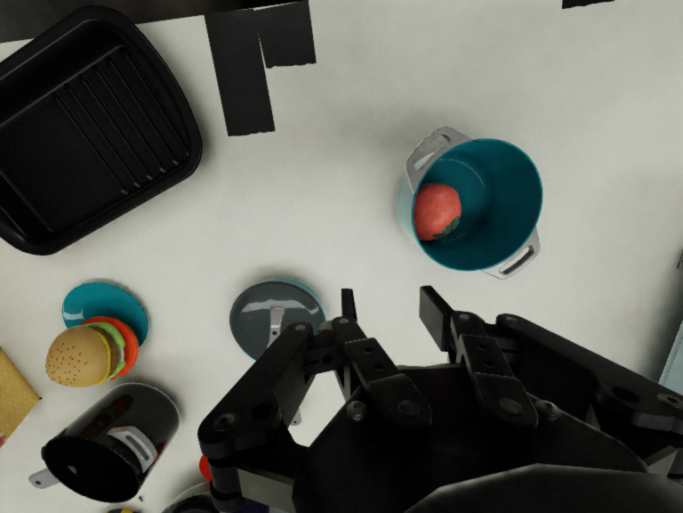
The range from the camera to the black pot near (116, 428) is twenty-nine centimetres.
A straight line from the teal pot near (510, 190) to the black pot near (116, 428) would be forty-nine centimetres long.
From the lens, the point at (550, 362) is about ten centimetres away.
Of the black baking tray near (87, 103) and the point at (598, 210), the lower depth value goes to the black baking tray near (87, 103).
Seen from the camera, the point at (621, 119) lies further off than the point at (561, 362) by about nineteen centimetres.
